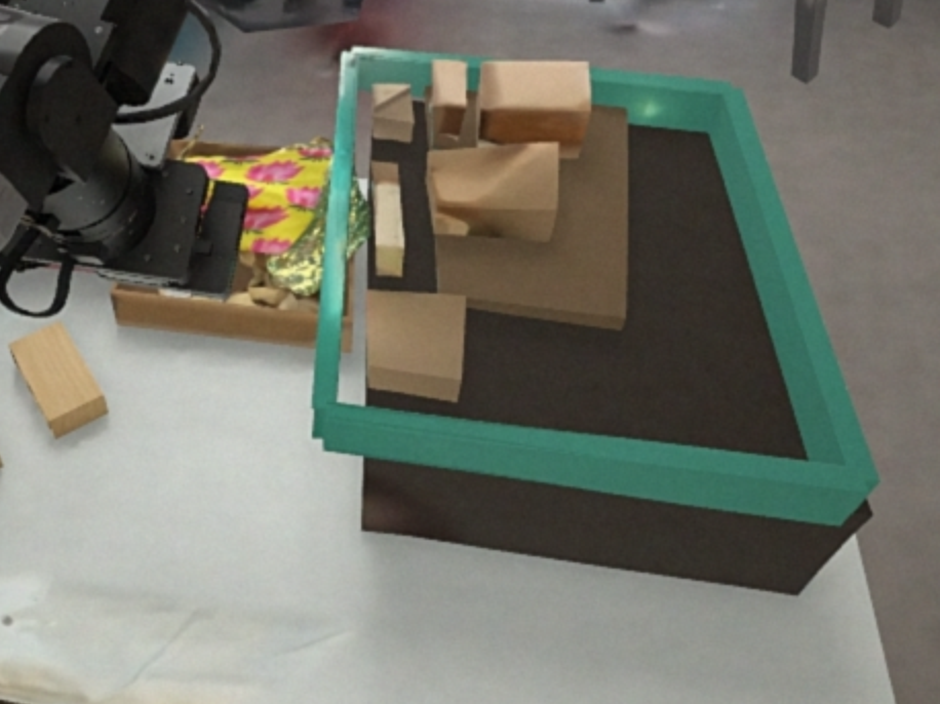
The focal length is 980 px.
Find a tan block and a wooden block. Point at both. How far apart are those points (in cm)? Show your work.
Tan block: pixel (503, 206), depth ≈ 79.2 cm
Wooden block: pixel (79, 395), depth ≈ 86.5 cm
Offset in the image plane ≈ 39.6 cm
Depth offset = 86.5 − 79.2 = 7.3 cm
Straight-line distance = √(offset in the image plane² + depth offset²) = √(39.6² + 7.3²) = 40.3 cm
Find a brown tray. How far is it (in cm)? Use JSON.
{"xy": [298, 325], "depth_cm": 91.7}
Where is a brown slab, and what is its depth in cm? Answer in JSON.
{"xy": [592, 263], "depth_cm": 80.2}
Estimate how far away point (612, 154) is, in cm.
89.1
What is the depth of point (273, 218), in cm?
96.9
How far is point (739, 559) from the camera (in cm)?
76.0
